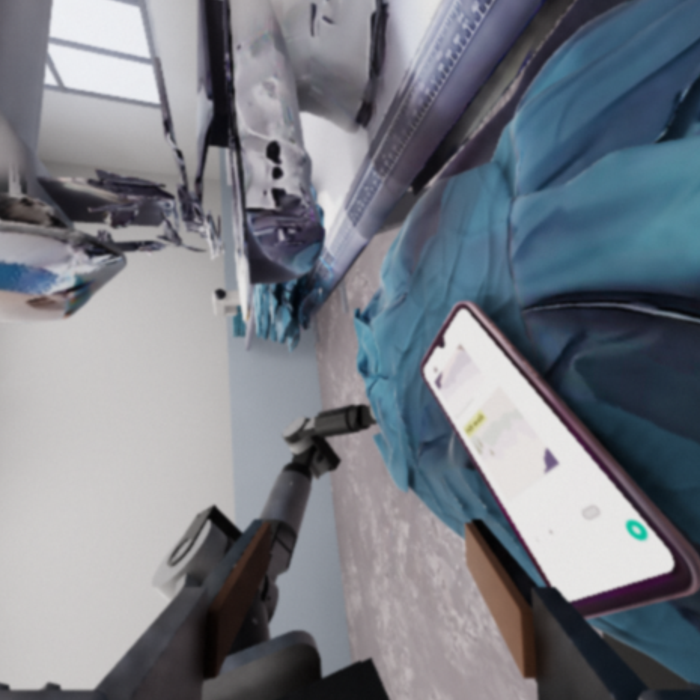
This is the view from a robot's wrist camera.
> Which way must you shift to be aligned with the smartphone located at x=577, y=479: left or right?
right
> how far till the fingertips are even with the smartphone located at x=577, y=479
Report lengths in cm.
2.7 cm
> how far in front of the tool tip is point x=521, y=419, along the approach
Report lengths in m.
0.050 m
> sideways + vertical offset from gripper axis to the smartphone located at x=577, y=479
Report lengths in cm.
right: 9.8 cm, up: 1.4 cm
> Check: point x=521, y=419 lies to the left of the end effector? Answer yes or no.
no
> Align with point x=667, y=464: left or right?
right
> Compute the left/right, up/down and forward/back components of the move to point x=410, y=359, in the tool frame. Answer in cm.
right: 4.2 cm, up: 7.1 cm, forward: 18.0 cm
